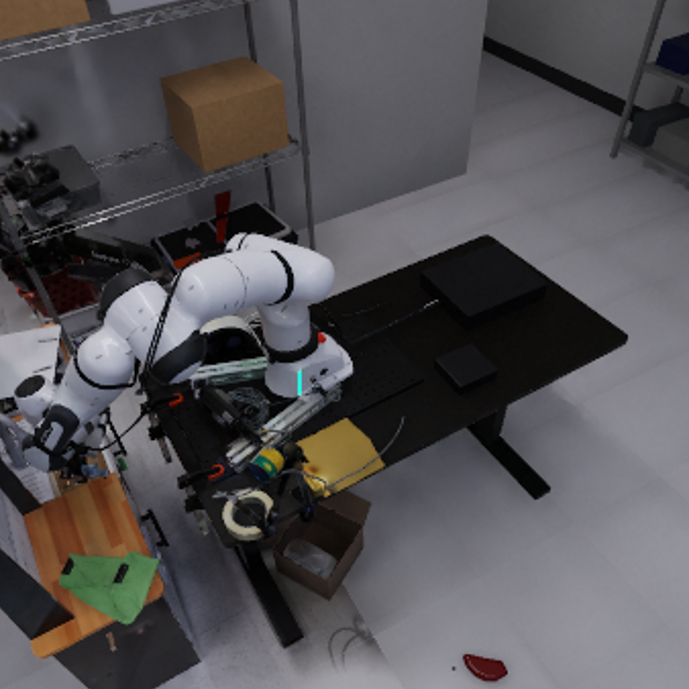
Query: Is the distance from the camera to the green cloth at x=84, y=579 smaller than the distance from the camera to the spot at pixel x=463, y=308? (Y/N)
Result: Y
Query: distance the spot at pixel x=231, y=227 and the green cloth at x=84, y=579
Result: 6.1 feet
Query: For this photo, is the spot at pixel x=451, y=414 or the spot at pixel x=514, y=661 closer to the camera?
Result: the spot at pixel x=451, y=414
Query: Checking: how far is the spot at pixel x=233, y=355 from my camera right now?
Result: 5.6 feet
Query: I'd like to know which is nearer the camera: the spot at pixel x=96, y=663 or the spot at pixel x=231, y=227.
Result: the spot at pixel x=96, y=663
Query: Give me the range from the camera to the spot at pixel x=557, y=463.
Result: 7.4 feet
